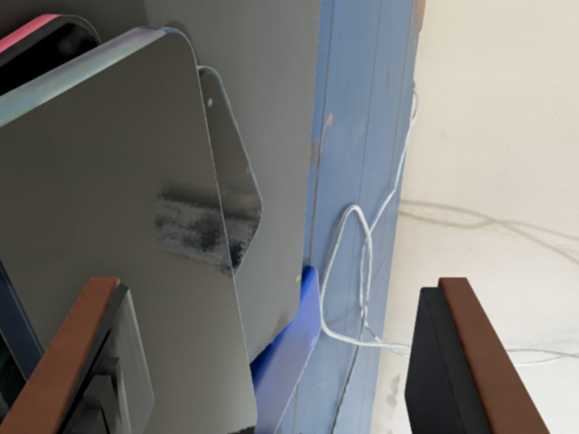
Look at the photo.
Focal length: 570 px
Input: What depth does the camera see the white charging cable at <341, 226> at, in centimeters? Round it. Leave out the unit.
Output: 49
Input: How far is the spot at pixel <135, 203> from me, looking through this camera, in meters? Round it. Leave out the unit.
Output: 0.14
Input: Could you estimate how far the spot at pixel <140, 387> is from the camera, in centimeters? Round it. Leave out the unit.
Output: 9
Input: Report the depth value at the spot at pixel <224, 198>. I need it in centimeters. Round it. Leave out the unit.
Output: 20
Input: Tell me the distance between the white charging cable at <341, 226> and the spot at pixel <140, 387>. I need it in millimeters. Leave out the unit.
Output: 400
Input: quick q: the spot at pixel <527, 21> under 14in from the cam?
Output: No.
